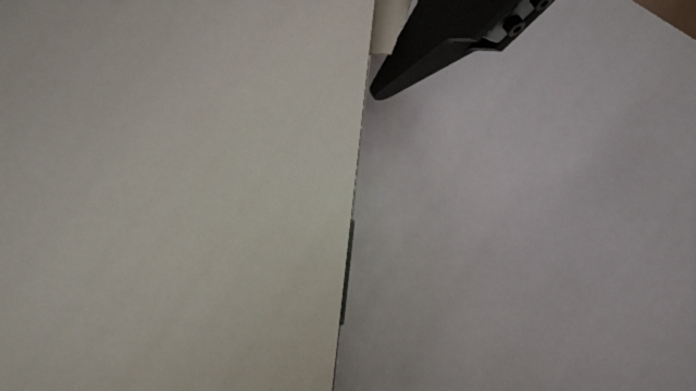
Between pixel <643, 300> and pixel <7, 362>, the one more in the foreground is pixel <7, 362>.
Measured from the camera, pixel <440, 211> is 0.459 m away.
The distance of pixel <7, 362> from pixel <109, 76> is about 0.078 m.
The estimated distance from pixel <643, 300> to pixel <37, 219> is 0.184 m.
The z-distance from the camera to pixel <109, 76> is 0.390 m.
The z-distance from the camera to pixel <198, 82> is 0.391 m.
